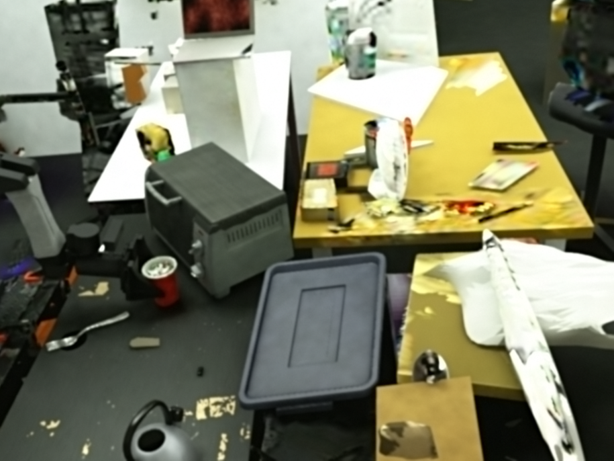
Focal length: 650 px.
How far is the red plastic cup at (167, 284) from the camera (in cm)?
154.9
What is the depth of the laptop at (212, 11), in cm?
207.5
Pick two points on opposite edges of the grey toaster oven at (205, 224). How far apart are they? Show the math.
True span ≈ 29.3 cm
Opposite edges: (174, 253), (260, 175)
Span in the image = √((260 - 174)² + (253 - 175)²) = 116 px
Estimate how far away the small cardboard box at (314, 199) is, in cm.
169.3
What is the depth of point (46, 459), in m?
1.188
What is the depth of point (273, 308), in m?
1.298
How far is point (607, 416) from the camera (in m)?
1.033
